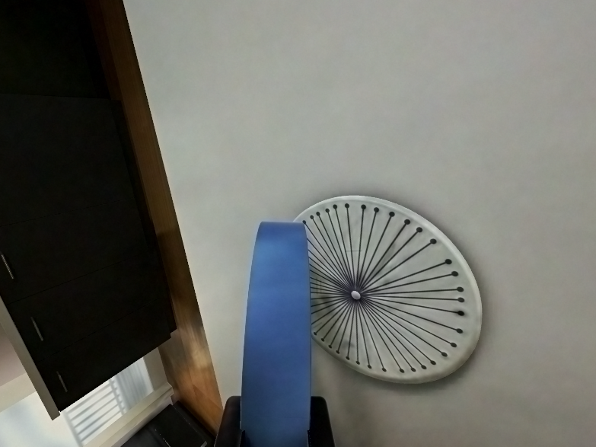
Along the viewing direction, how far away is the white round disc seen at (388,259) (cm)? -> about 12.2 cm
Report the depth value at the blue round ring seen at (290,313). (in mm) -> about 71 mm
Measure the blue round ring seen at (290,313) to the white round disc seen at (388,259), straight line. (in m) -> about 0.067 m
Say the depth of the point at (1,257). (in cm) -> about 126.2 cm
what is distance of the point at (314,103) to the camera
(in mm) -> about 127 mm
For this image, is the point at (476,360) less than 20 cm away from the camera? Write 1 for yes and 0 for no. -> 1
